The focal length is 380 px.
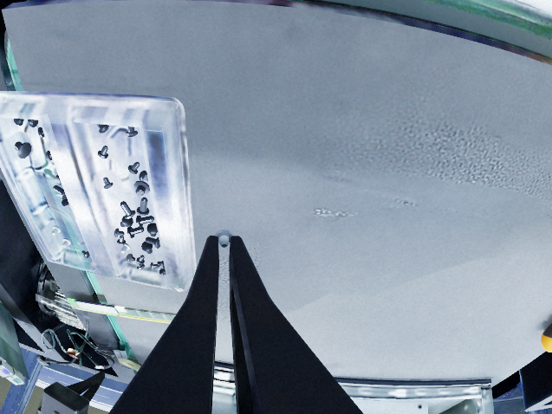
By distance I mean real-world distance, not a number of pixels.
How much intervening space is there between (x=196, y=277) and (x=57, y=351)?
1.782ft

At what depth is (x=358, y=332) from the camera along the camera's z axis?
28.8cm

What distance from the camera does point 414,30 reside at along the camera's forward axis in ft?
0.397

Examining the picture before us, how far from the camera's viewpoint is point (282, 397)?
2.59 inches

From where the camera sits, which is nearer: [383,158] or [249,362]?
[249,362]

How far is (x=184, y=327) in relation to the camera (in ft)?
0.264

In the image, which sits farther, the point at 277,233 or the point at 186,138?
the point at 277,233

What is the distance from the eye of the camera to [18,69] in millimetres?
139

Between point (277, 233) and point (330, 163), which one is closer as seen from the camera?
point (330, 163)

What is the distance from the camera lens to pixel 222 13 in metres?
0.122

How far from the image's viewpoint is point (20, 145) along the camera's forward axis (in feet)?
0.534

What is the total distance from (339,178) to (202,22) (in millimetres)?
93

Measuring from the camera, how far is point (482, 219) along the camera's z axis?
0.187 m

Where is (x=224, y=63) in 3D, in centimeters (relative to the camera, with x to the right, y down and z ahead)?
(-1.9, -5.5, 13.7)

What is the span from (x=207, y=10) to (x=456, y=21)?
0.145 metres

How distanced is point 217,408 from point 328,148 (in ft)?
0.994

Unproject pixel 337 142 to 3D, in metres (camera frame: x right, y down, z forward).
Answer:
(0.027, -0.027, 0.160)
